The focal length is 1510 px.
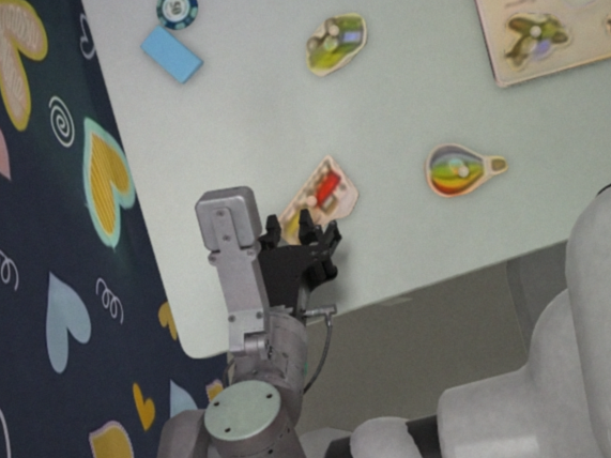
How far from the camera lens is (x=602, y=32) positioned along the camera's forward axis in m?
1.314

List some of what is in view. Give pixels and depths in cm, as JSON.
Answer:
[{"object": "wooden puzzle board", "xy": [583, 9], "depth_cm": 132.0}, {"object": "poker chip", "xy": [172, 13], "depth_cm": 142.1}, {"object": "blue rectangular block", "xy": [173, 52], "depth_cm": 141.3}]

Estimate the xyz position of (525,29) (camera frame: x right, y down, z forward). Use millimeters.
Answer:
(194, -176, 1331)

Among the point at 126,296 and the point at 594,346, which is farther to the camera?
the point at 126,296

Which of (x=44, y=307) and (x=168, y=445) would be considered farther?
(x=44, y=307)

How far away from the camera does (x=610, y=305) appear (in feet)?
2.067

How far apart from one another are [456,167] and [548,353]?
52.7 centimetres

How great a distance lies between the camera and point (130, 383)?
4.407ft

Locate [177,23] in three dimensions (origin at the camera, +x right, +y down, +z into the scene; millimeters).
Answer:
(-120, -193, 1420)

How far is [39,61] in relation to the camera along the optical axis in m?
1.341

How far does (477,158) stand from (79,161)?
35.6 cm

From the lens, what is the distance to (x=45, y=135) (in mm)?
1306

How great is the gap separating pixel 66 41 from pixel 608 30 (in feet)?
1.633

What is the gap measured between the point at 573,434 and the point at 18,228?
0.544 meters

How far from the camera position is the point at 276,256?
128.7 cm

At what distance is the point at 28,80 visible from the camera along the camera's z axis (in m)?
1.305

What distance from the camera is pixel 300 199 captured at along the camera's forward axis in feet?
4.519

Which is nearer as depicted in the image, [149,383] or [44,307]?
[44,307]
